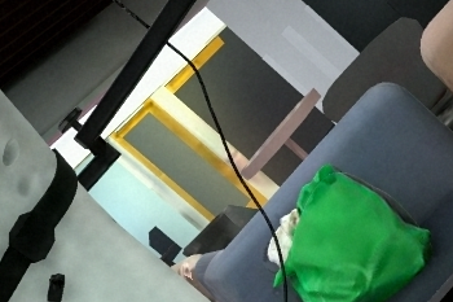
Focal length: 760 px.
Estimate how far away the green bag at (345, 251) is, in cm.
197.7
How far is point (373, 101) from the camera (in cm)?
198.0
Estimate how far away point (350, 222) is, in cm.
182.3
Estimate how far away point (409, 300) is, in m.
1.684
